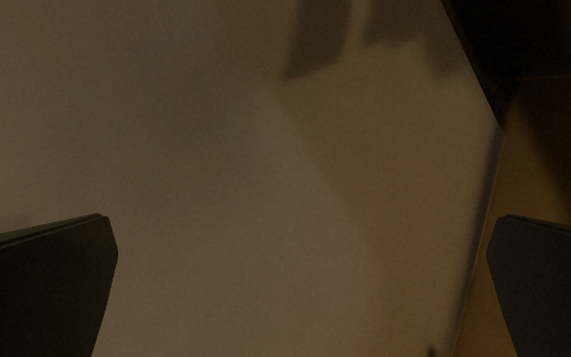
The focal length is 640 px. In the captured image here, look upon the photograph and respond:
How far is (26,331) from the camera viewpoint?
0.278ft

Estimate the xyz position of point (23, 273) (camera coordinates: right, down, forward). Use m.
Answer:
(-0.034, 0.012, 0.083)

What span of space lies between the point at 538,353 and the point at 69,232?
0.08 m

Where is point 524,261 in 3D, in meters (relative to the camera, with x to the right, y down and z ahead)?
(0.040, 0.014, 0.106)

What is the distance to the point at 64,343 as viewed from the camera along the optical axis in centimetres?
9.8

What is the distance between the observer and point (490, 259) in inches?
4.89

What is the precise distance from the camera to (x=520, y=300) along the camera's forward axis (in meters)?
0.11

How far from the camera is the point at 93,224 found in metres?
0.11

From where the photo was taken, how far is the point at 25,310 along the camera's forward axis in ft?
0.28

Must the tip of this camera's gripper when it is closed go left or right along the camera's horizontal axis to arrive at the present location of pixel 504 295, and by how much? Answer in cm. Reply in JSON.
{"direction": "right", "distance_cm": 3.7}

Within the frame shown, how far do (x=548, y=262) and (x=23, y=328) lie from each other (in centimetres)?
7.6

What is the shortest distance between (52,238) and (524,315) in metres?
0.08

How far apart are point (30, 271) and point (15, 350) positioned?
1.0 cm

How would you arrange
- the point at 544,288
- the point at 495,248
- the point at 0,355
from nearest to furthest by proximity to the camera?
the point at 0,355 < the point at 544,288 < the point at 495,248

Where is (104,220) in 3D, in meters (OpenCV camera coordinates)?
(-0.033, 0.008, 0.117)

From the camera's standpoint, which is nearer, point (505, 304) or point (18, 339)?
point (18, 339)

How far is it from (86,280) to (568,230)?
0.251ft

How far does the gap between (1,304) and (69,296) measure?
2.2 centimetres

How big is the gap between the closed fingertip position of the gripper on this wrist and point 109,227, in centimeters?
3.7

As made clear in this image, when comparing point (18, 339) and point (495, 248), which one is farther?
point (495, 248)

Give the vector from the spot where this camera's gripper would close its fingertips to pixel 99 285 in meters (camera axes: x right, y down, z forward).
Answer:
(-0.036, 0.009, -0.009)

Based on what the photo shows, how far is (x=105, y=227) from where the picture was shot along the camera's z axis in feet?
0.39

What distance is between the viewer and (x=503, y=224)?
4.59 inches

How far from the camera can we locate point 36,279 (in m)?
0.09

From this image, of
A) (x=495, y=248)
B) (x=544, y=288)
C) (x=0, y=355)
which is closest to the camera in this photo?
(x=0, y=355)
